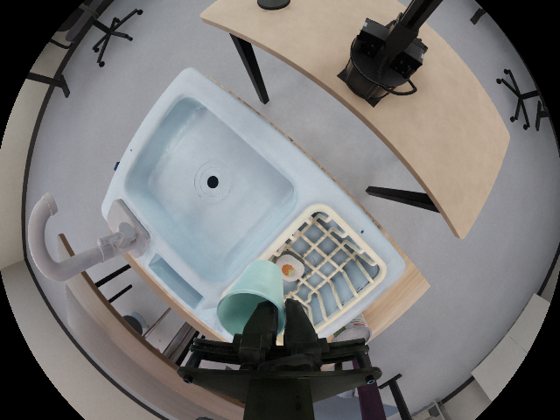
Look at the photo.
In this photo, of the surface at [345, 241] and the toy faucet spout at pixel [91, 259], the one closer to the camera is the toy faucet spout at pixel [91, 259].
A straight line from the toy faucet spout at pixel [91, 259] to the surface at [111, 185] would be thirteen centimetres long.
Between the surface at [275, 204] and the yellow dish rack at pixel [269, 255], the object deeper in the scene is the surface at [275, 204].
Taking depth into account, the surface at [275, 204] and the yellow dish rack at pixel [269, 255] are eight centimetres apart.
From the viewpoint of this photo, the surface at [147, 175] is twenty-six centimetres away.
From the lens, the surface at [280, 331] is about twelve centimetres away.
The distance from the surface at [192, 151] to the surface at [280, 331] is twenty-six centimetres.
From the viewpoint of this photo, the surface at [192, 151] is twenty-six centimetres away.
